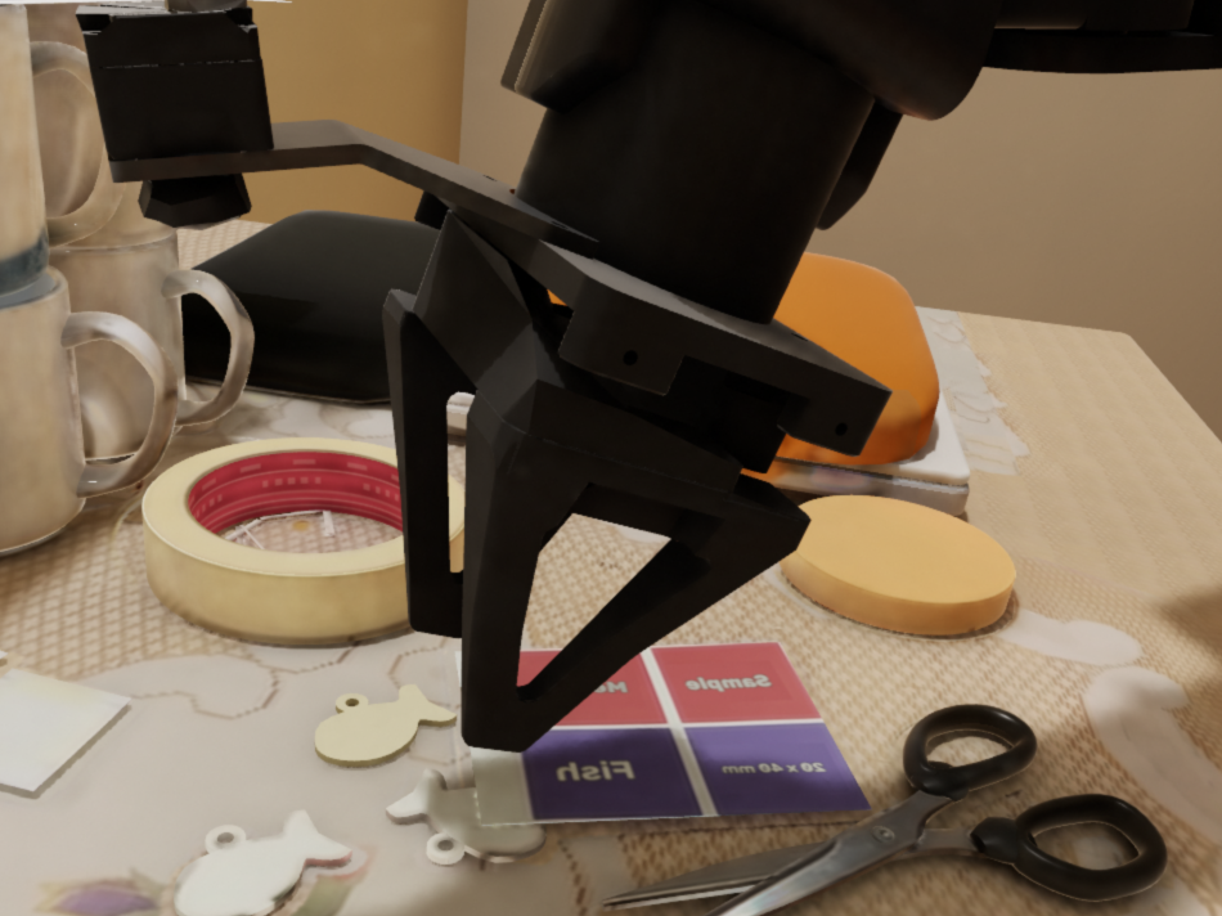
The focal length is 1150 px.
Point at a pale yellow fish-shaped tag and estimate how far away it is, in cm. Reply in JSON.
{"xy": [344, 731], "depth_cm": 32.1}
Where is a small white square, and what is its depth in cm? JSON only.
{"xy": [31, 746], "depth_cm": 30.1}
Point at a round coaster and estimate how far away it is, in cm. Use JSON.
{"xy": [943, 564], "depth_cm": 43.1}
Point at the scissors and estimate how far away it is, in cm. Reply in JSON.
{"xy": [940, 786], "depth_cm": 32.1}
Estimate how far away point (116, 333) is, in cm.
38.8
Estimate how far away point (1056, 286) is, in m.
1.962
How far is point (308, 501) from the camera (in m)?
0.440
